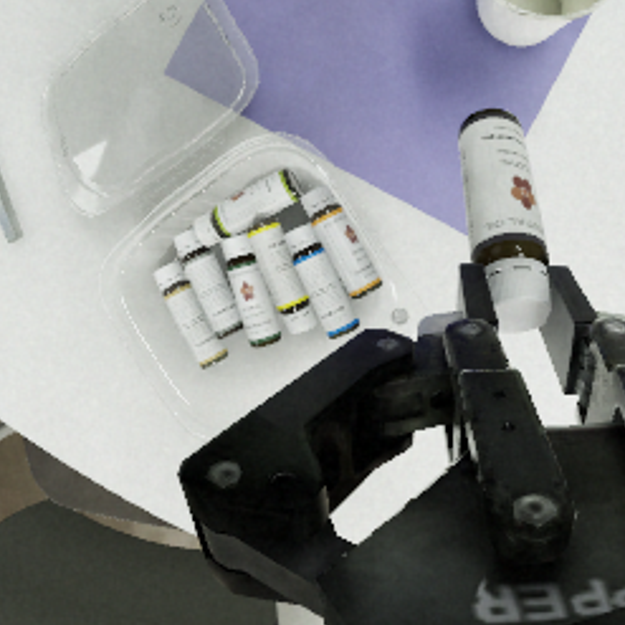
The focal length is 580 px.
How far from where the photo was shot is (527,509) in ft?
0.227

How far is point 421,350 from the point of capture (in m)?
0.127

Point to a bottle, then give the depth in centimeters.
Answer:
(517, 244), 15.3 centimeters

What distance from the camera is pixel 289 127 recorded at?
388 mm

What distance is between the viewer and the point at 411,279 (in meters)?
0.393

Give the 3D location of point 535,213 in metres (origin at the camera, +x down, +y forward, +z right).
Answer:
(-0.029, 0.161, 0.066)

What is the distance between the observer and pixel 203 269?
0.395 meters

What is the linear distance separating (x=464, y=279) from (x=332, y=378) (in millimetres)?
59

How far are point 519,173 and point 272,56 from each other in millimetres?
271

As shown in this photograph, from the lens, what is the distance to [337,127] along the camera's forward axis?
1.250 ft

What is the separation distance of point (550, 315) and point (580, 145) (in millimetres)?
259

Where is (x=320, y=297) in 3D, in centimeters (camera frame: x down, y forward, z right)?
(-1.0, 38.1, 0.5)

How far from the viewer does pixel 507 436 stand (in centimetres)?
8.4

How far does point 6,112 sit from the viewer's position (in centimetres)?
43.6

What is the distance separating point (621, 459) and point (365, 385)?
4.9cm
